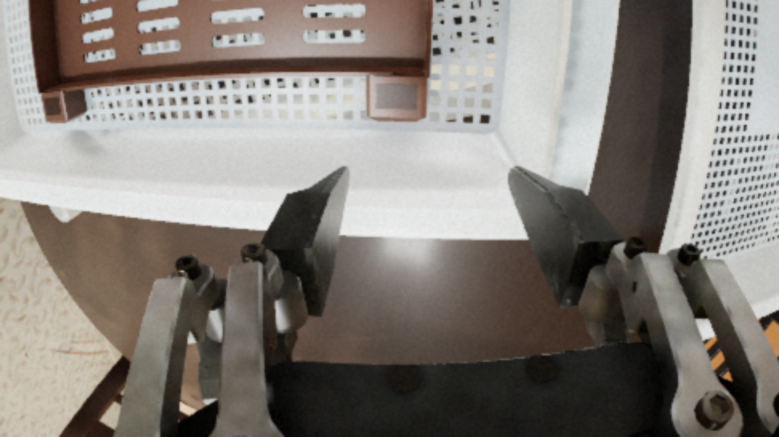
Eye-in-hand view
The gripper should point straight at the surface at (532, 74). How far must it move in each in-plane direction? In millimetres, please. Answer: 57 mm right and 27 mm up.
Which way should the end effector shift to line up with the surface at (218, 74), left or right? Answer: Left, as far as I can tell.
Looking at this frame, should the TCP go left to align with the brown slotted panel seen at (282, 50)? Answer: yes
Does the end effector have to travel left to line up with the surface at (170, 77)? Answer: yes
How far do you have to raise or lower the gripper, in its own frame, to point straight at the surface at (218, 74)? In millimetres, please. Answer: Looks like 27 mm up.
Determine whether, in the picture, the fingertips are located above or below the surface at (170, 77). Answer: In the picture, the fingertips are below the surface at (170, 77).
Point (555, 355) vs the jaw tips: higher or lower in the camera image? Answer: Point (555, 355) is lower in the camera image.
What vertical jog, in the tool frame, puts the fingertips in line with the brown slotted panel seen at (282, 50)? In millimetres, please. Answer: Roughly 36 mm up.
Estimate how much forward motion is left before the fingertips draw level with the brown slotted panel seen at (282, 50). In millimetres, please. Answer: That'd be 103 mm.
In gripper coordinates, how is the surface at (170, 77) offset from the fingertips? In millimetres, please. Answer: It's 153 mm left, 28 mm up and 83 mm forward.
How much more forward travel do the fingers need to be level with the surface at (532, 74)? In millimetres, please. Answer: Still 62 mm.
